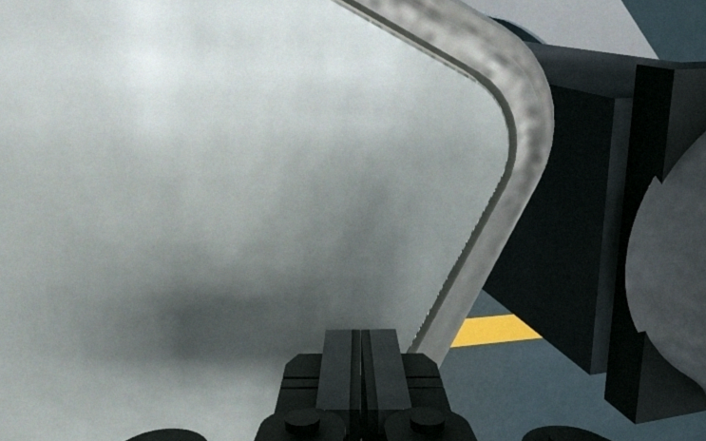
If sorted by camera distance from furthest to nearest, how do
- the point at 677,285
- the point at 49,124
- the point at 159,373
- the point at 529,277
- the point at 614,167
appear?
the point at 529,277
the point at 614,167
the point at 677,285
the point at 159,373
the point at 49,124

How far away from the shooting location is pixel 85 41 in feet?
0.47

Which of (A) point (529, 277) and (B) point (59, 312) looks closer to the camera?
(B) point (59, 312)

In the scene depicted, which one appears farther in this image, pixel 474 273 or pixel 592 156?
pixel 592 156

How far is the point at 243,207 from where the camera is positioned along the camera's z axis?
16.1 cm

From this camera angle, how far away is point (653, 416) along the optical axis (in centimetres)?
38.1

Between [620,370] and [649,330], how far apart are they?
0.03 meters

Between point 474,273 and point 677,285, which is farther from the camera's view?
point 677,285

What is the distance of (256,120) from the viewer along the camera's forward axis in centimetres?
15.6

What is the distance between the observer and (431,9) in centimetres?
16.1

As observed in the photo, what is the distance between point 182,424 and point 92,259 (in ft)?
0.14

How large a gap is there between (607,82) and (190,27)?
1.033 feet

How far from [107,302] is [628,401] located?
300 millimetres

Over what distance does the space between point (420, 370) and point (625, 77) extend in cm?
34.2

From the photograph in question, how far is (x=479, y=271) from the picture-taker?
18.2 centimetres

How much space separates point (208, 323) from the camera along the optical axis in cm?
16.5

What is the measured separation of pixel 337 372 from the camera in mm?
129

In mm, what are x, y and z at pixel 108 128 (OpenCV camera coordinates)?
(-46, -17, 149)

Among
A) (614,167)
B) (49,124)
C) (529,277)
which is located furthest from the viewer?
(529,277)

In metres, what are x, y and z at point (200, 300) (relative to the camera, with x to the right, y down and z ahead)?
(-0.032, 0.017, 0.163)

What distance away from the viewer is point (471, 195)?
0.18 metres

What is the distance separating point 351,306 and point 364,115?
4.3 centimetres

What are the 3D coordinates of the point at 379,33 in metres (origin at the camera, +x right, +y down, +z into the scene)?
(0.005, -0.038, 0.159)
